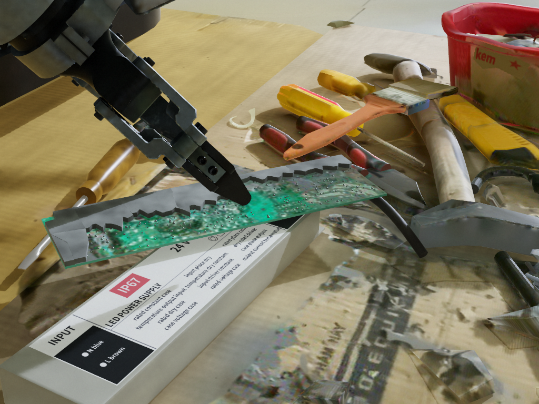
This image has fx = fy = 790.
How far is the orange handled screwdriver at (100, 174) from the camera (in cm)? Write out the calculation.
Actual size ≈ 2.2 cm
Endpoints: (93, 167), (114, 186)
Size in the image = sqrt((114 - 93)^2 + (186 - 167)^2) = 28 px
Depth = focal length * actual size / size in the image = 790 * 2.2 / 28 = 62.1 cm
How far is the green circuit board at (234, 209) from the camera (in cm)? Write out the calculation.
Actual size ≈ 22.6 cm
Endpoints: (52, 243), (375, 184)
Size in the image = sqrt((375 - 52)^2 + (243 - 184)^2) = 328 px
Depth = focal length * actual size / size in the image = 790 * 22.6 / 328 = 54.4 cm
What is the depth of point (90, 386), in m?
0.383
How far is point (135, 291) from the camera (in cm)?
45.4
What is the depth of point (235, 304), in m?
0.471
